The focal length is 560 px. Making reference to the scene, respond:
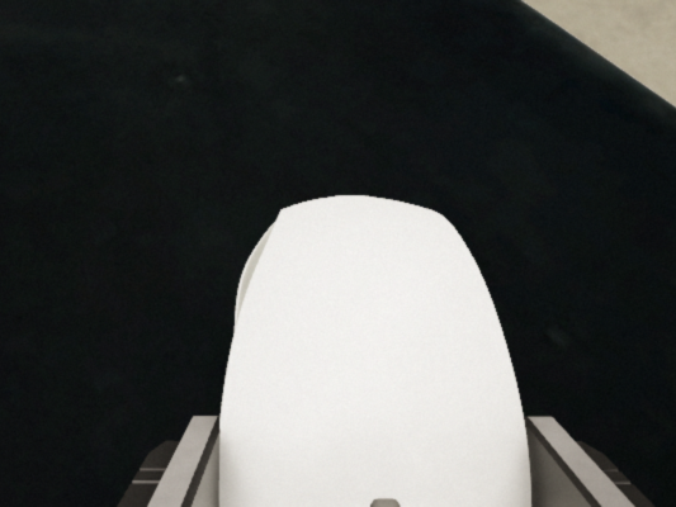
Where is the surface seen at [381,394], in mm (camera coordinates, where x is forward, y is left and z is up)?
(100, -8, -25)

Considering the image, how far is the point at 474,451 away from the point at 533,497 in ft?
0.057

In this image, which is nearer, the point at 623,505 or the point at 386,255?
the point at 623,505

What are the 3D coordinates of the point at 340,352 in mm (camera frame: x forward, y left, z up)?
(103, 0, -18)

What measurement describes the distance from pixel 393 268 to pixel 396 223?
0.014m

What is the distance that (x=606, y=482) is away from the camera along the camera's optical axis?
92mm

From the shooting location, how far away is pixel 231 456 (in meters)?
0.106

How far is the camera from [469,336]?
0.358 ft

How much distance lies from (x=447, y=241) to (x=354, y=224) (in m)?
0.020

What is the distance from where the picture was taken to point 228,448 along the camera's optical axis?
0.107 meters

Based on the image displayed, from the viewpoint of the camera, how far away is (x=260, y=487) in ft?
0.336

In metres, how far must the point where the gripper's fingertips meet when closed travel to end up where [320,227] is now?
0.051

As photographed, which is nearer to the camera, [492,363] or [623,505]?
[623,505]

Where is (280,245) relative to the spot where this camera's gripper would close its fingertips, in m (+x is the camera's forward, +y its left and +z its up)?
(0.002, 0.019, 0.046)

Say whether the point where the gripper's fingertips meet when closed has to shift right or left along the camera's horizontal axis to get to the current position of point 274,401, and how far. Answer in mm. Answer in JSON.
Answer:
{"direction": "left", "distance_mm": 19}

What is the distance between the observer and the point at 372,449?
0.324 feet

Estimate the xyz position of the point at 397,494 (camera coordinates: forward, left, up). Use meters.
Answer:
(0.098, -0.010, -0.042)

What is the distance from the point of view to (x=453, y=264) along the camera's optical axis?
0.381 feet

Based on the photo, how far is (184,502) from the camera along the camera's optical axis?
8.5 cm

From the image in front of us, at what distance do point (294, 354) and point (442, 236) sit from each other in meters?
0.042

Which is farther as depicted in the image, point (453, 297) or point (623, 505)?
point (453, 297)

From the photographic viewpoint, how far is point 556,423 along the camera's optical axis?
0.113 metres

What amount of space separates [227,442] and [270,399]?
0.043 ft
